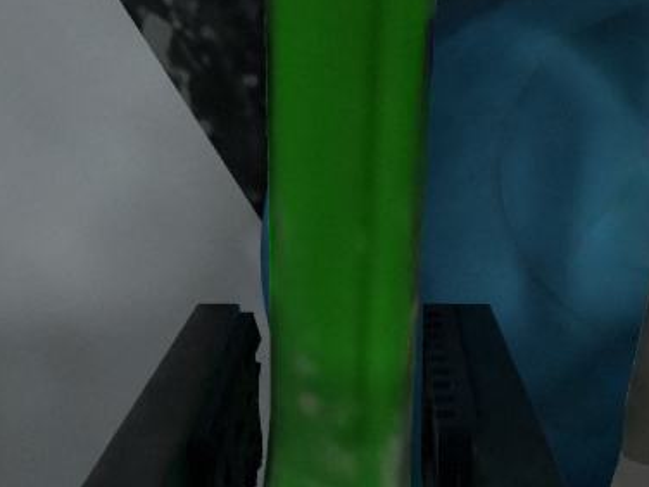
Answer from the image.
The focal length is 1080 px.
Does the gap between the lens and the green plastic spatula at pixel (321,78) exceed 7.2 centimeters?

Yes

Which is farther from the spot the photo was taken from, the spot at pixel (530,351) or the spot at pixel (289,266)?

Of the pair the spot at pixel (530,351) and the spot at pixel (289,266), the one farther out is the spot at pixel (530,351).

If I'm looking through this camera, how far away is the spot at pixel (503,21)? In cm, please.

Along the camera's viewing axis, the spot at pixel (503,21) is 17.4 centimeters out.

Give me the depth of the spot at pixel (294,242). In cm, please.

From the look of it, the spot at pixel (294,242) is 13.5 centimeters from the camera.

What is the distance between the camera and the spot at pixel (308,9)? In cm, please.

The depth at the spot at pixel (308,9) is 12.1 centimeters.

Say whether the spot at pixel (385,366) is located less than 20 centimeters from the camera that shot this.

Yes

